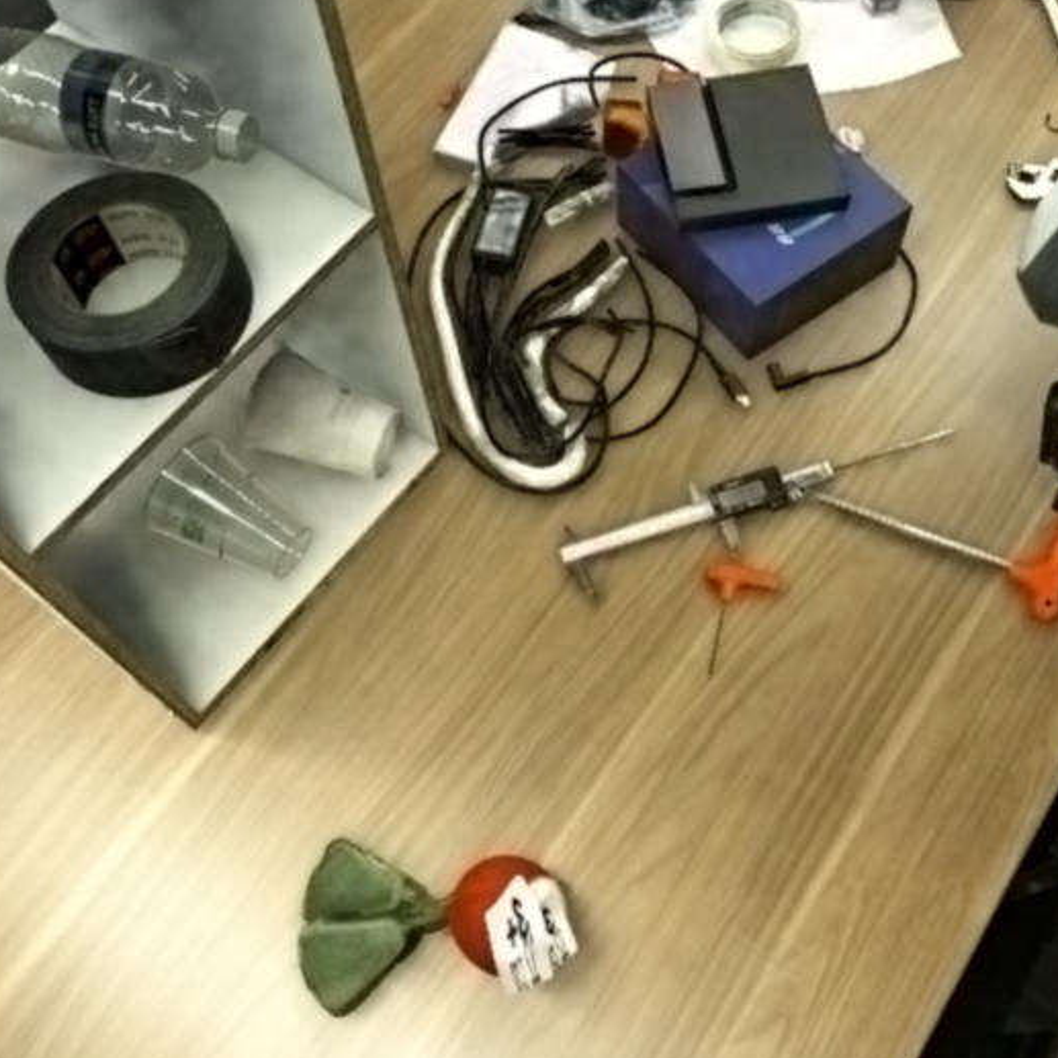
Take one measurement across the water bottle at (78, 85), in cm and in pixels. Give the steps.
True size ≈ 6.7 cm
Endpoints: (62, 153), (88, 47)
Apparent size = √((88 - 62)² + (153 - 47)²) = 109 px
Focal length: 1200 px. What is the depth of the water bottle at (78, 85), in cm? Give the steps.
Depth = focal length · true size / apparent size = 1200 · 6.7 / 109 = 73.8 cm
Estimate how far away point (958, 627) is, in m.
0.94
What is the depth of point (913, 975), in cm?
83.7
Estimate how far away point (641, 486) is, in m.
1.01
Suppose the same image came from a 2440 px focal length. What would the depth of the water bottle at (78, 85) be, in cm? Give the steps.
Depth = focal length · true size / apparent size = 2440 · 6.7 / 109 = 150.0 cm
